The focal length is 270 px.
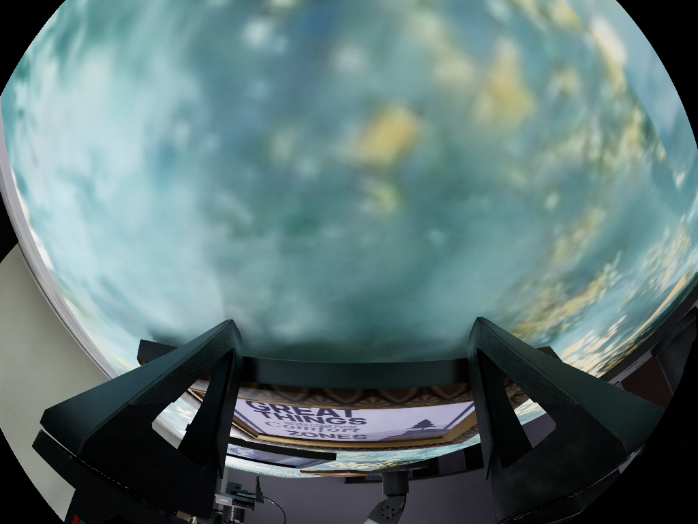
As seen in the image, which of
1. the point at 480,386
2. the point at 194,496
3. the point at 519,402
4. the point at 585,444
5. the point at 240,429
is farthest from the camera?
the point at 240,429

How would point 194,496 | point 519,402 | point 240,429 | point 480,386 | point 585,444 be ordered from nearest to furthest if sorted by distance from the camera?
point 585,444 → point 194,496 → point 480,386 → point 519,402 → point 240,429

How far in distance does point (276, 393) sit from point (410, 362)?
0.06 metres

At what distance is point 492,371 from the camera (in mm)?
85

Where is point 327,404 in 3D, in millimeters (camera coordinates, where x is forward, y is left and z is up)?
(99, 9, -59)

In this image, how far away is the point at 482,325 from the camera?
0.09 metres

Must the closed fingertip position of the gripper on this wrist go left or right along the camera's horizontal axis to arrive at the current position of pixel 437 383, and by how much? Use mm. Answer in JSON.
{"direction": "right", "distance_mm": 33}

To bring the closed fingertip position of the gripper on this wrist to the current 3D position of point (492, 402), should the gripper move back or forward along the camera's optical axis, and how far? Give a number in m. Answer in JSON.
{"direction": "back", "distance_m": 0.022}

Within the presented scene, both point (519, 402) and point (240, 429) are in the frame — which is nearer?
point (519, 402)

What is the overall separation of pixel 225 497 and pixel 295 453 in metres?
0.38

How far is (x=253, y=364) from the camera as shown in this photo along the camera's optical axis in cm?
10.2

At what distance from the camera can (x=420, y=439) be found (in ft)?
0.59

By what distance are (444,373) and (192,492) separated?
104 mm

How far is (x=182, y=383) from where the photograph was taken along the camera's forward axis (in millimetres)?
60

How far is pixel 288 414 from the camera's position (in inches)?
5.30

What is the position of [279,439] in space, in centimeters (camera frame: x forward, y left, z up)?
(18.5, 5.8, -14.9)

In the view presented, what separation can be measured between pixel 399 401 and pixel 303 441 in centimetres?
14.2

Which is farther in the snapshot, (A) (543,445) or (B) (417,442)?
(B) (417,442)

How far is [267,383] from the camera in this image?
95 millimetres

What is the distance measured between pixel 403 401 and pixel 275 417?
0.301 ft

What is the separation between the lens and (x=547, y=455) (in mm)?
42

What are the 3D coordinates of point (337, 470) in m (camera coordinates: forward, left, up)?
(0.613, 0.035, -0.610)

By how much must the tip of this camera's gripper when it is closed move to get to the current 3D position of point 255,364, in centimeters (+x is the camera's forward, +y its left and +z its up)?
(0.2, 4.1, -1.5)

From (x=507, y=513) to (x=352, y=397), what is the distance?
0.07 meters

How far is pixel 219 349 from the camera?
0.08 meters

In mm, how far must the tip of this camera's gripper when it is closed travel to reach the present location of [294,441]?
155
